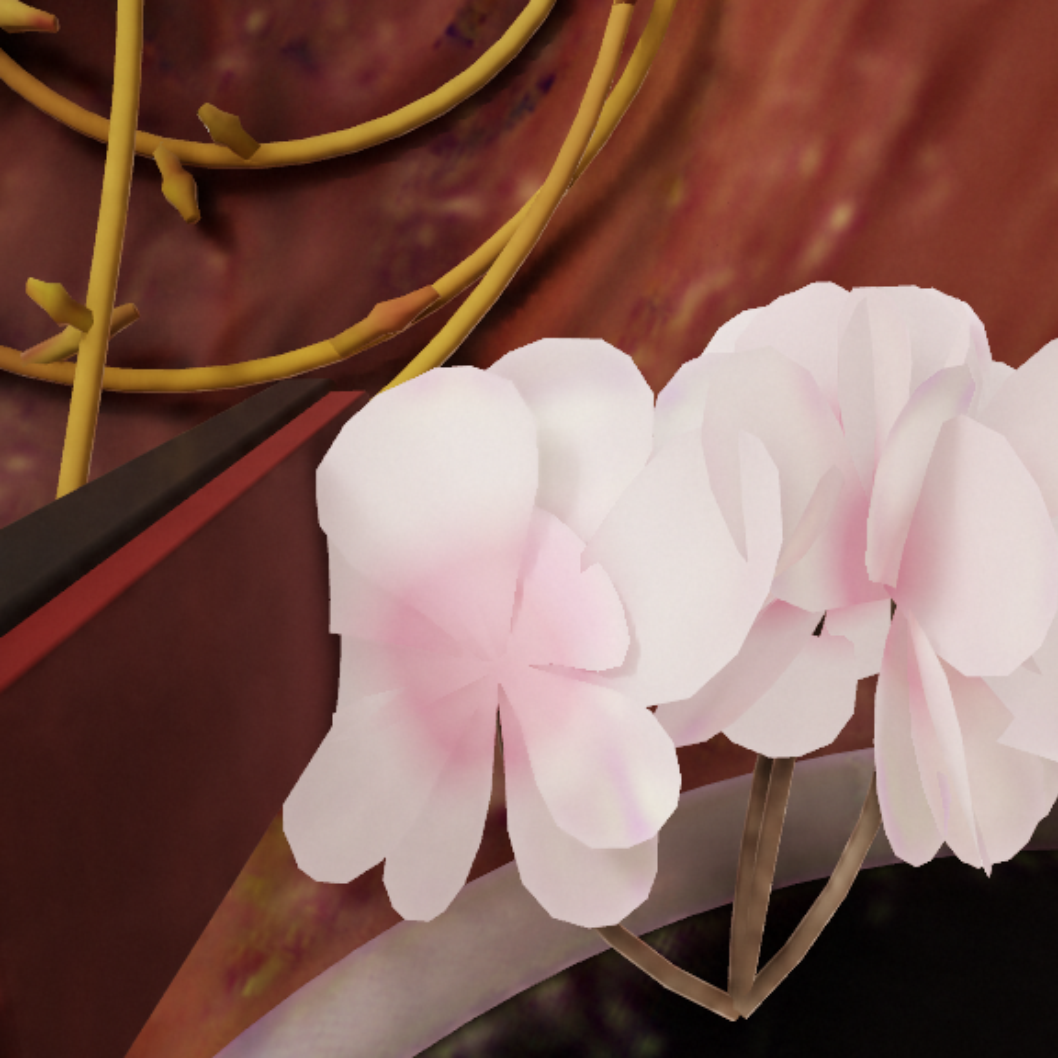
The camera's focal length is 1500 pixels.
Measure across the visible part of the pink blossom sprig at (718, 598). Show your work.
Actual size ≈ 5.9 cm
Opposite edges: (699, 1004), (732, 319)
Size in pixels = sqrt((732 - 699)^2 + (1004 - 319)^2) = 686 px
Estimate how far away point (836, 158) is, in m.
0.20
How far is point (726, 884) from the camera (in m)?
0.18
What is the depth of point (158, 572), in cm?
7.8
